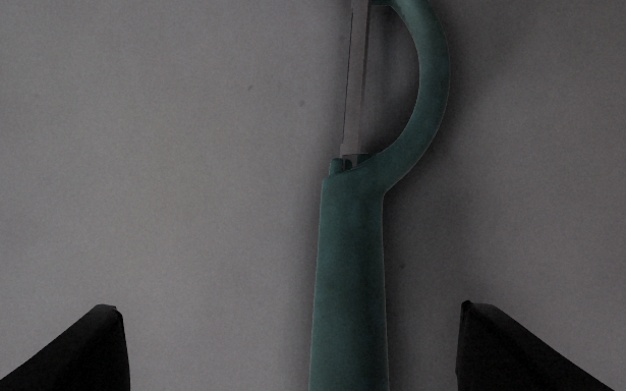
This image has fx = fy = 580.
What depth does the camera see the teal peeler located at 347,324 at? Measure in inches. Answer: 5.9 inches
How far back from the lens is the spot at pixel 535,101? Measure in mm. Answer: 170 millimetres
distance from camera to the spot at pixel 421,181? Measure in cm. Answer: 17.2 centimetres
